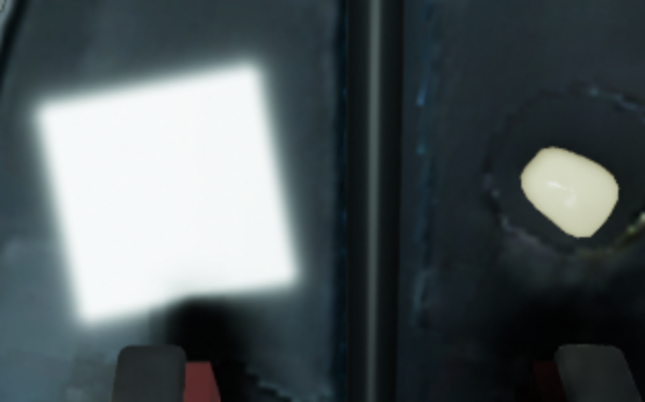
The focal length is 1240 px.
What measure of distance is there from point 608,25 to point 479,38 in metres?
0.012

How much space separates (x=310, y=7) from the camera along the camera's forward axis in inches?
4.62

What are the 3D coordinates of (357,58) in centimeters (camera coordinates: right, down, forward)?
(0.3, -1.3, 11.4)

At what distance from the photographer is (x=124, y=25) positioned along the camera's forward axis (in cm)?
11.7

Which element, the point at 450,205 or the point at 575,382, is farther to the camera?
the point at 450,205

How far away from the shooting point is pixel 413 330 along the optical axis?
0.122 metres

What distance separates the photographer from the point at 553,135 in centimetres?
12.0

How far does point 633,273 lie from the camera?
12.2cm

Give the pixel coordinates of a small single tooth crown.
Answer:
(575, 180)

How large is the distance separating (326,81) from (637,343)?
3.9 centimetres

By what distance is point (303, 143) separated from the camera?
0.119m

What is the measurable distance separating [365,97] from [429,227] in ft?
0.049

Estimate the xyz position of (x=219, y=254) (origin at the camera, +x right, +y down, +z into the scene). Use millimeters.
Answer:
(-10, 5, 120)

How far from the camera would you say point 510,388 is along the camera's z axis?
0.123 m

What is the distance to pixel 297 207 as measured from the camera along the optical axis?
119mm

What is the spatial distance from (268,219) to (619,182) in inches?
1.33
